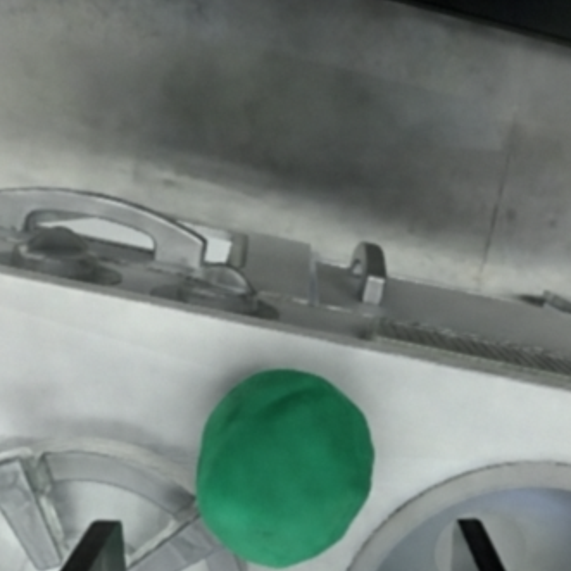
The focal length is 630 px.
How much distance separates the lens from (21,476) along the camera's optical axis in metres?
0.230

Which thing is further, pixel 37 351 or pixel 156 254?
pixel 156 254

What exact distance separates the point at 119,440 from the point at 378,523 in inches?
4.42

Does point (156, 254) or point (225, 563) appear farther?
point (156, 254)

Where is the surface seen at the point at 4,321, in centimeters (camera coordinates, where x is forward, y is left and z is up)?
(24.8, 10.8, -1.5)

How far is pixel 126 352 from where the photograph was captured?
0.249 meters

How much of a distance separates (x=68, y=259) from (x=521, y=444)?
20.7 centimetres

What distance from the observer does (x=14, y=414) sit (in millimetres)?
255

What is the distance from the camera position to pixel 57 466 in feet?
0.803

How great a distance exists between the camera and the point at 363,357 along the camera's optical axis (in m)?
0.245

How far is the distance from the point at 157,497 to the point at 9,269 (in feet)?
0.347

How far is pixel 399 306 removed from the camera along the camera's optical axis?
37.7 cm

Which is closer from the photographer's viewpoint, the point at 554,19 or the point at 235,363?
the point at 235,363

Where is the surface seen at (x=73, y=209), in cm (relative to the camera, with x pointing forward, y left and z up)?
(35.5, 11.6, 4.1)

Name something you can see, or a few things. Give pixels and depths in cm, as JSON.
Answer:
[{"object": "green ball", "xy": [299, 461], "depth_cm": 19.0}, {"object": "stove knob", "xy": [56, 244], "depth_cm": 29.0}]

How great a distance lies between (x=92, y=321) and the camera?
24.7 centimetres

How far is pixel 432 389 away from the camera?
0.246 m

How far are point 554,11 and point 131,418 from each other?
57.0cm
